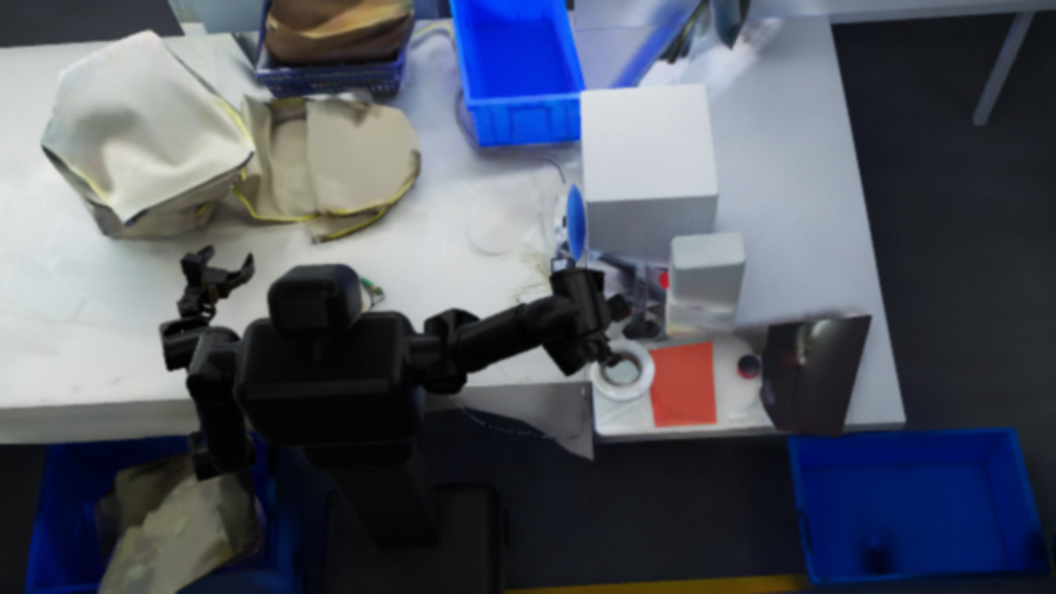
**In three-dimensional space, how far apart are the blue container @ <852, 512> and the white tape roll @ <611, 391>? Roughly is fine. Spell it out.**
one hundred one centimetres

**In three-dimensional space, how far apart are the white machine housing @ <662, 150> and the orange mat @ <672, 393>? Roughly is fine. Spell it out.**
fifty-eight centimetres

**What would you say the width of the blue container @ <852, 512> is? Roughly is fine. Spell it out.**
forty-one centimetres

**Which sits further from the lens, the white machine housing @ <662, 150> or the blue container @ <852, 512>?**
the blue container

